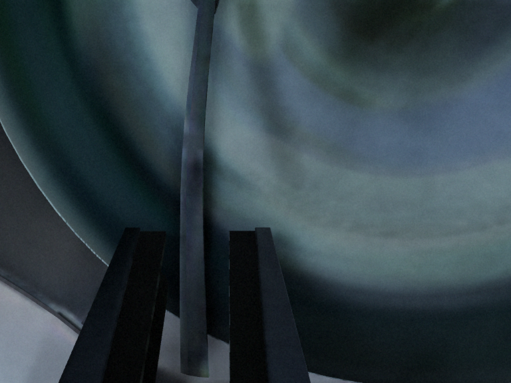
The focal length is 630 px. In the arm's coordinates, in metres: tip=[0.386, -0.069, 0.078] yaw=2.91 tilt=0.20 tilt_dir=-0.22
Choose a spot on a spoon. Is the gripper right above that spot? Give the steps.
Spoon: pixel (191, 314)
Going straight down, the gripper lands at: (218, 216)
Error right in the image ≈ -0.005 m
Error up in the image ≈ -0.029 m
Image right, in the arm's axes = (cos(yaw), sin(yaw)) = (cos(2.91), sin(2.91)) = (-0.973, 0.230)
Image up, in the arm's axes = (-sin(yaw), cos(yaw)) = (-0.230, -0.973)
Move = error right · image right + error up · image up = -0.005 · (-0.973, 0.230) + (-0.029) · (-0.230, -0.973) = (0.012, 0.027) m
New position = tip + move = (0.386, -0.069) + (0.012, 0.027) = (0.398, -0.042) m
Distance to move = √(0.012² + 0.027²) = 0.030 m
Lined up (within 0.02 m)? 0.030 ≥ 0.02, so no
